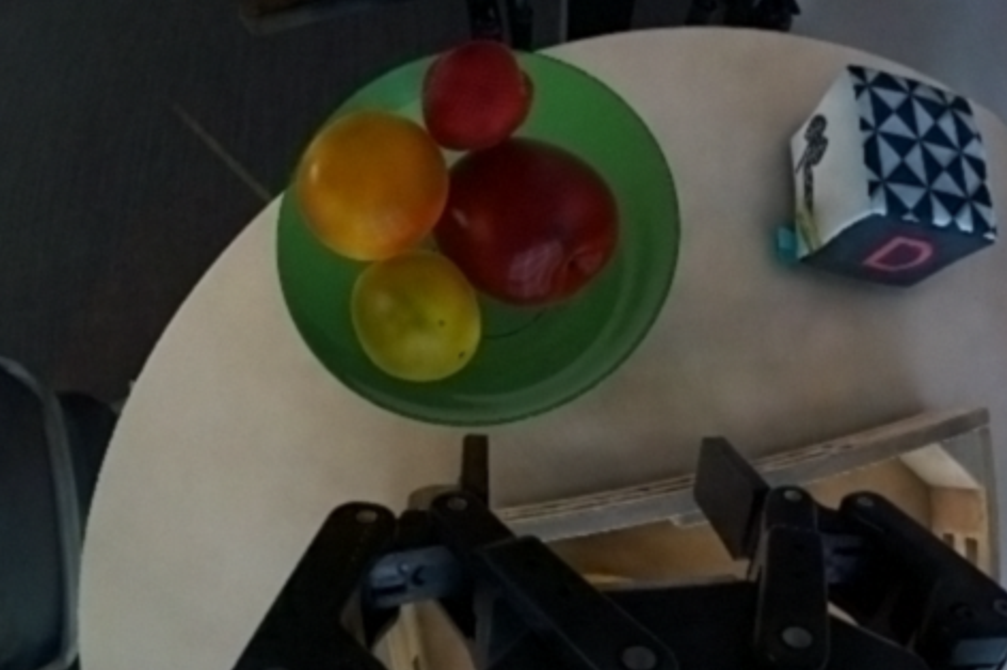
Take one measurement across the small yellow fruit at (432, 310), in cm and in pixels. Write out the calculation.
Real size ≈ 4.8 cm
Endpoints: (358, 338), (473, 296)
Apparent size = √((473 - 358)² + (338 - 296)²) = 122 px
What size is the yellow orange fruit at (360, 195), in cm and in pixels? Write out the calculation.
Real size ≈ 5.8 cm
Endpoints: (318, 238), (426, 130)
Apparent size = √((426 - 318)² + (238 - 130)²) = 153 px
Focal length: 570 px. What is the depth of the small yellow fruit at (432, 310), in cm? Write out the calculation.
Depth = focal length × real size / apparent size = 570 × 4.8 / 122 = 22.4 cm
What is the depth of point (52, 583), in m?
0.55
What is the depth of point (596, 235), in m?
0.22
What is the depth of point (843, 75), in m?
0.21
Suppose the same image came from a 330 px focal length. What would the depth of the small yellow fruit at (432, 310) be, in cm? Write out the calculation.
Depth = focal length × real size / apparent size = 330 × 4.8 / 122 = 13.0 cm
